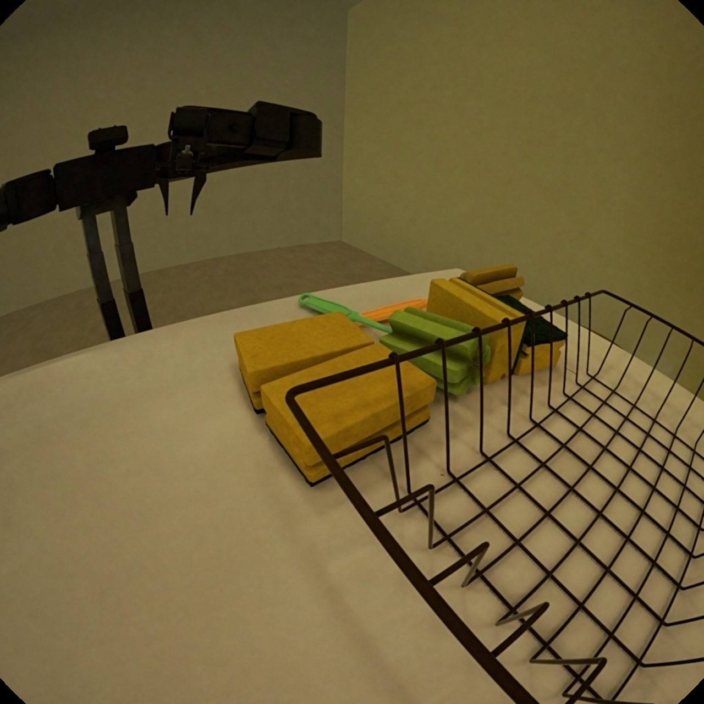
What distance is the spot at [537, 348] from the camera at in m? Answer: 0.279
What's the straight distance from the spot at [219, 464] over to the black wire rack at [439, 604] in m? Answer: 0.173
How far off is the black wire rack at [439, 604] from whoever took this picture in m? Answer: 0.064
